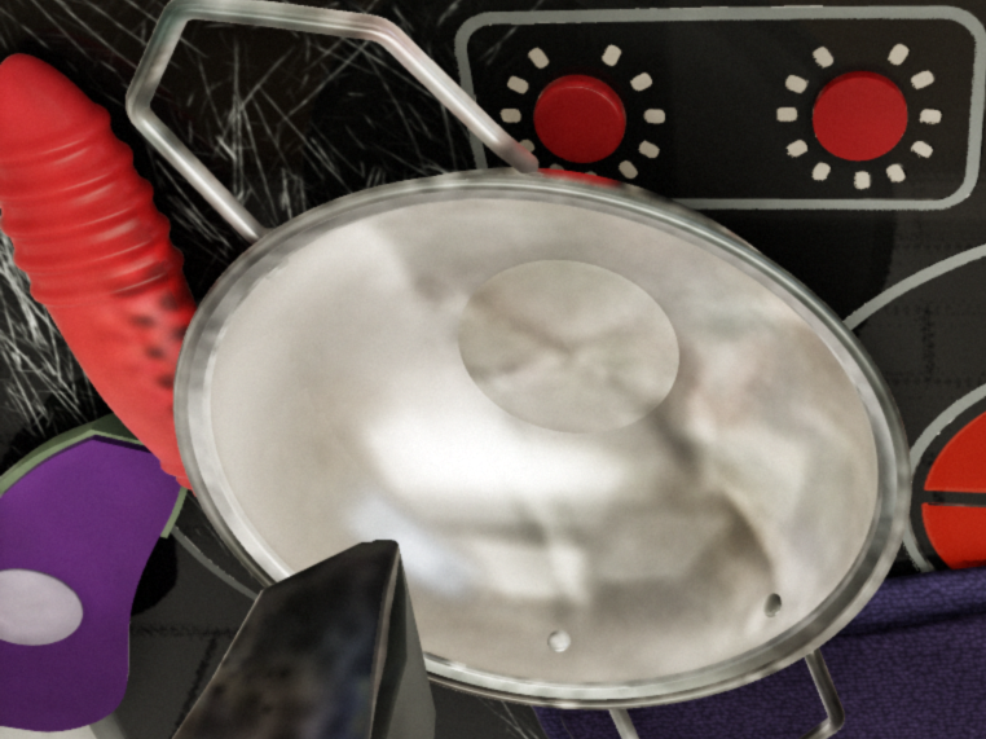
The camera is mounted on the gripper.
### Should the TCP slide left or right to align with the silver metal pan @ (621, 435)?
left

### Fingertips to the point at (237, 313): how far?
9.2 centimetres

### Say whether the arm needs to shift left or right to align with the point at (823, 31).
right

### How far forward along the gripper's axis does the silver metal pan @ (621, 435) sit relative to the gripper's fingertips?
9.6 centimetres

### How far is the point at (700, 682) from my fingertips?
9.9 centimetres

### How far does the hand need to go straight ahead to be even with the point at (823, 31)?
8.5 centimetres

